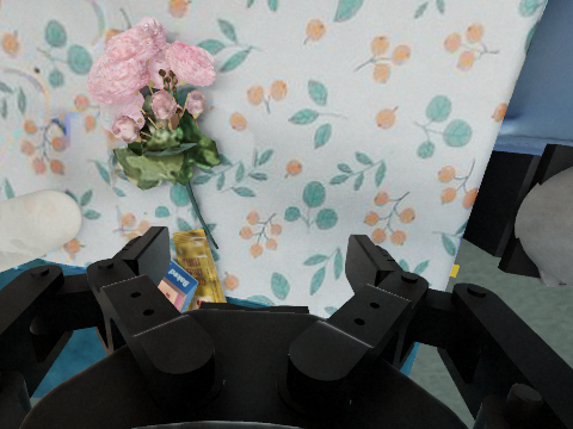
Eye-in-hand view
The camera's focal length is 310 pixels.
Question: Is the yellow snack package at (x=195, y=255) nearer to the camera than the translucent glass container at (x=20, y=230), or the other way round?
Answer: The translucent glass container.

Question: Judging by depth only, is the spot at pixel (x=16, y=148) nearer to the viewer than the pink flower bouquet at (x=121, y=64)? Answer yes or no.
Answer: No.

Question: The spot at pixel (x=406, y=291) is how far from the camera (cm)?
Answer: 10.0 cm.

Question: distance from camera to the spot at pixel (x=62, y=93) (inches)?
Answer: 15.0 in.

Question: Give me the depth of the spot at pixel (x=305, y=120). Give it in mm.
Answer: 400 mm.

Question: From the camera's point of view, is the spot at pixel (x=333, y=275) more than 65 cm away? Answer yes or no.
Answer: No.

